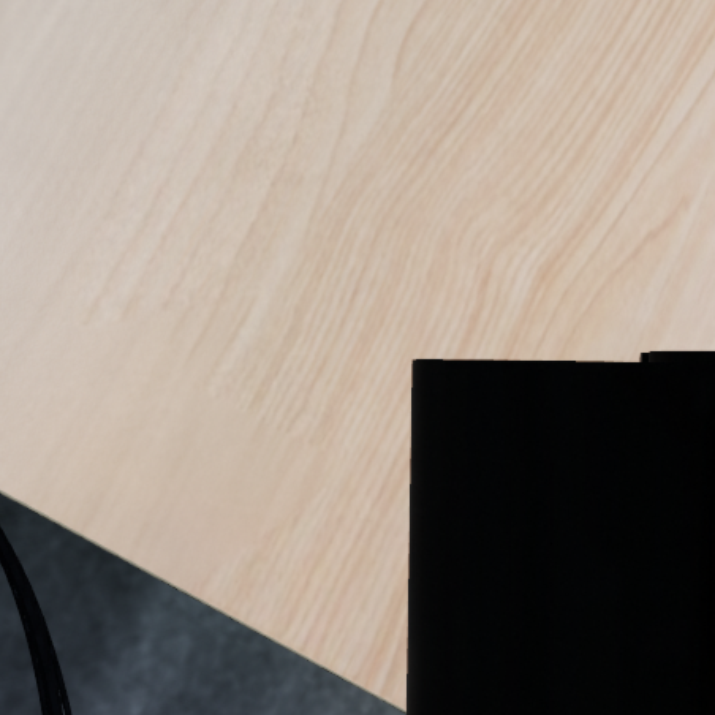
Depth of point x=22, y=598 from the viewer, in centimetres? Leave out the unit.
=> 90.2
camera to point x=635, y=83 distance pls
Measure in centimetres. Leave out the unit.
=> 35.6
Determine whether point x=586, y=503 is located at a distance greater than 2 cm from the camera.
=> yep
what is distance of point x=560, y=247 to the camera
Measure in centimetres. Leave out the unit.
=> 34.7
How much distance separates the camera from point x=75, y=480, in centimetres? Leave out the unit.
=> 28.0
